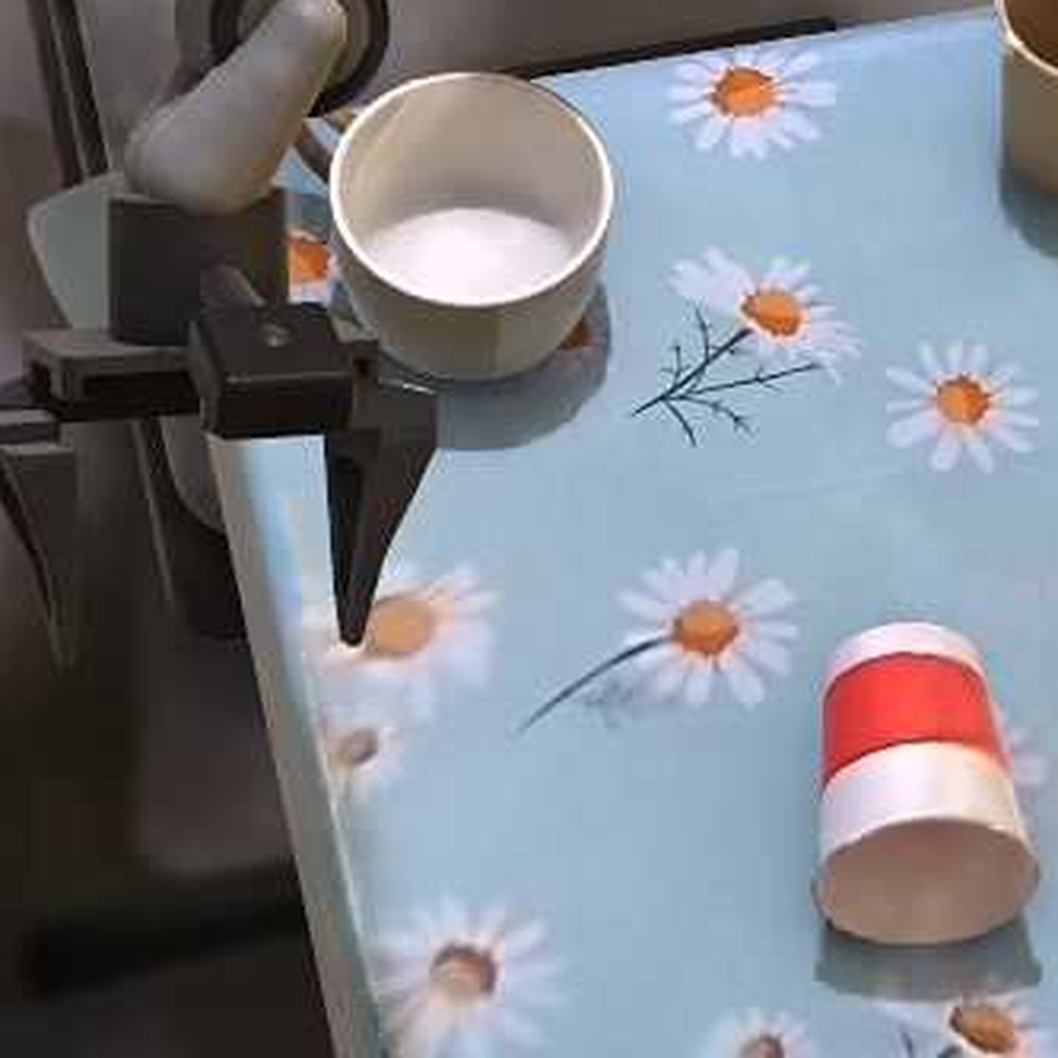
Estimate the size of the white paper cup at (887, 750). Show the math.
True size ≈ 11.1 cm
Edges: (853, 636), (945, 943)
Size in pixels = √((945 - 853)² + (943 - 636)²) = 320 px
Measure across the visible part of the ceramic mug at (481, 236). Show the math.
True size ≈ 11.4 cm
Edges: (423, 76), (528, 365)
Size in pixels = √((528 - 423)² + (365 - 76)²) = 307 px
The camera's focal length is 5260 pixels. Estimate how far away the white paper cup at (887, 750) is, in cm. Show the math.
Depth = focal length × true size / size in pixels = 5260 × 11.1 / 320 = 182.5 cm
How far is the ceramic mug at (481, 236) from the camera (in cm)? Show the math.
Depth = focal length × true size / size in pixels = 5260 × 11.4 / 307 = 195.3 cm
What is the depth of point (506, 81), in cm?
194.0
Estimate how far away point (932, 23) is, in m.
2.039
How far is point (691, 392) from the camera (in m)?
1.947
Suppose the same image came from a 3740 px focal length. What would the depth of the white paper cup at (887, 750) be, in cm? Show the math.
Depth = focal length × true size / size in pixels = 3740 × 11.1 / 320 = 129.7 cm
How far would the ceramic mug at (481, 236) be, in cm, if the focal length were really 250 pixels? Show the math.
Depth = focal length × true size / size in pixels = 250 × 11.4 / 307 = 9.3 cm
